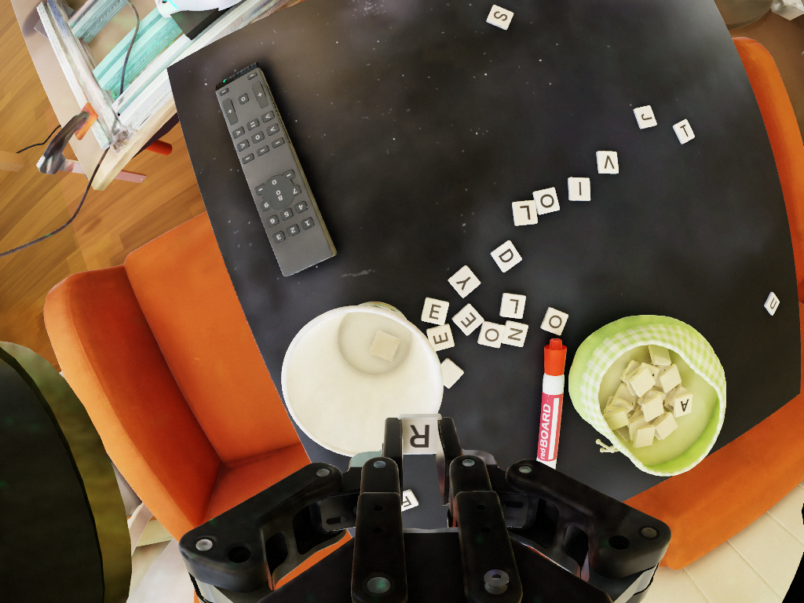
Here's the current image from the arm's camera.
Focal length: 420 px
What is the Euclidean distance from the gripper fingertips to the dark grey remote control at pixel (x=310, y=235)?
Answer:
I'd put it at 17.5 centimetres.
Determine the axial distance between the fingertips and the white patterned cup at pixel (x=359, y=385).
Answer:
Close to 13.0 centimetres.
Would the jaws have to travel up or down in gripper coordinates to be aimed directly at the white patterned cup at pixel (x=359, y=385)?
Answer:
Shift down.
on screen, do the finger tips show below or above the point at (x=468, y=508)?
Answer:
The finger tips appear above the point at (x=468, y=508) in the picture.
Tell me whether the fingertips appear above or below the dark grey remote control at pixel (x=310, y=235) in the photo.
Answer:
The fingertips appear below the dark grey remote control at pixel (x=310, y=235) in the photo.
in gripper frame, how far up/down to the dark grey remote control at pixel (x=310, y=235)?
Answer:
The gripper should go 8.7 centimetres up.
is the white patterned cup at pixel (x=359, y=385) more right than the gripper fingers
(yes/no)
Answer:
no
